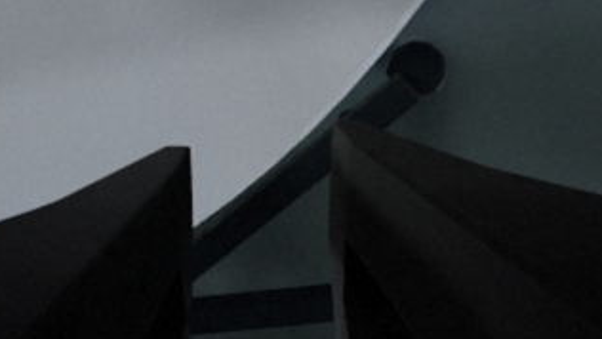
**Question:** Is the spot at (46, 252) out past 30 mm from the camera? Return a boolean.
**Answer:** True

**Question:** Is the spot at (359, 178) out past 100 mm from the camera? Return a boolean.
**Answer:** False

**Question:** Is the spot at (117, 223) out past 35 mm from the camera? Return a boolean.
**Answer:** True

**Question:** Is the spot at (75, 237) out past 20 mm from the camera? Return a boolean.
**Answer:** True

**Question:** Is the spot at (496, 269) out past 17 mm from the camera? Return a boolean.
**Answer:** True

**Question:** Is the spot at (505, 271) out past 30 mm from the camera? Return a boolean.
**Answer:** True

